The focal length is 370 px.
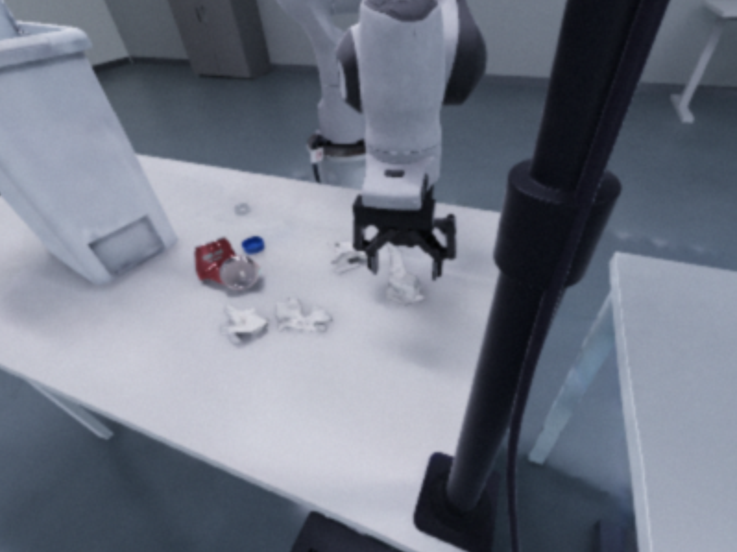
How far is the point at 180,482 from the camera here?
1.117 metres

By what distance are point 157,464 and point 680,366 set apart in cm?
135.6

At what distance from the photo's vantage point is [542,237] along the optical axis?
4.64 inches

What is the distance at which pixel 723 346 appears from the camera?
449 mm

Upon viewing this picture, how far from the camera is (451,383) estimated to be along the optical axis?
44.7 centimetres

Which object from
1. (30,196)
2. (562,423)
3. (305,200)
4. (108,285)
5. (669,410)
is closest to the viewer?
(669,410)

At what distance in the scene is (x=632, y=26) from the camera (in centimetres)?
8.2

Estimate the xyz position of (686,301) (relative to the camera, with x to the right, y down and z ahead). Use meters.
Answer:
(0.467, 0.039, 0.511)

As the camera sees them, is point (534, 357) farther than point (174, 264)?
No

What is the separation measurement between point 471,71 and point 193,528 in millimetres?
1256

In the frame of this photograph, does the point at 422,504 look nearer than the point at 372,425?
Yes

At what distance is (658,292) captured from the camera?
20.83 inches

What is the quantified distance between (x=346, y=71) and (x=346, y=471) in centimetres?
42.6

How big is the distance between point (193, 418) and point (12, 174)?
1.328 ft

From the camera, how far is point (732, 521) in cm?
31.0

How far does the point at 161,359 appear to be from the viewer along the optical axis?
517 mm

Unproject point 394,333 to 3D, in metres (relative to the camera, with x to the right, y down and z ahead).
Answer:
(0.040, 0.082, 0.516)
